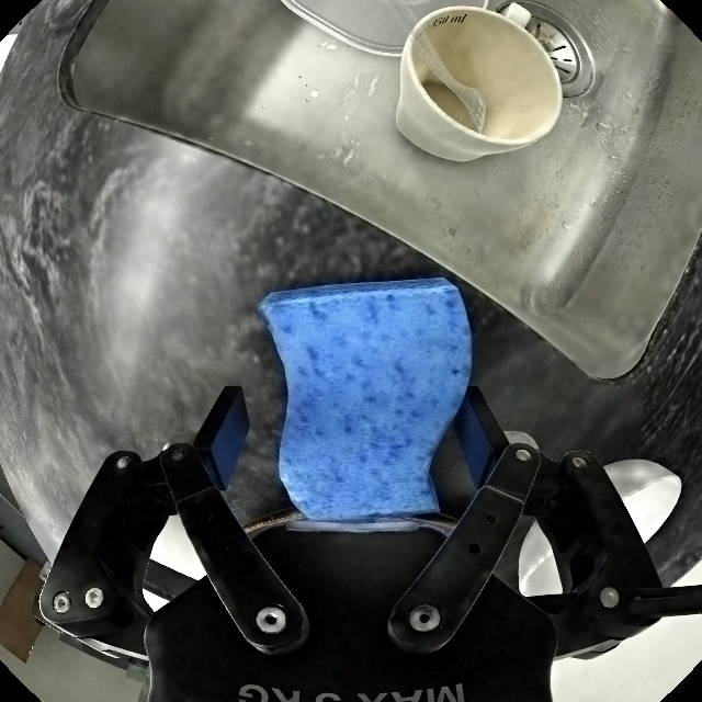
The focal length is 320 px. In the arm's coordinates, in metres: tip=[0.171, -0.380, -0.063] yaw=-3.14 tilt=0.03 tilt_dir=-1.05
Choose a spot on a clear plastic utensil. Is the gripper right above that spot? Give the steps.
Clear plastic utensil: at (421, 42)
Where the gripper would land: (350, 384)
Offset right in the image ≈ 0.036 m
Offset up in the image ≈ 0.173 m
Image right, in the arm's axes = (cos(yaw), sin(yaw)) = (cos(-3.14), sin(-3.14)) = (-1.000, -0.002)
Image up, in the arm's axes = (-sin(yaw), cos(yaw)) = (0.002, -1.000)
Move = offset right · image right + offset up · image up = 0.036 · (-1.000, -0.002) + 0.173 · (0.002, -1.000) = (-0.036, -0.173) m
Goal = tip + move = (0.171, -0.380) + (-0.036, -0.173) = (0.135, -0.553) m
Distance to move = √((-0.036)² + (-0.173)²) = 0.177 m
Lined up (within 0.02 m)? 0.177 ≥ 0.02, so no
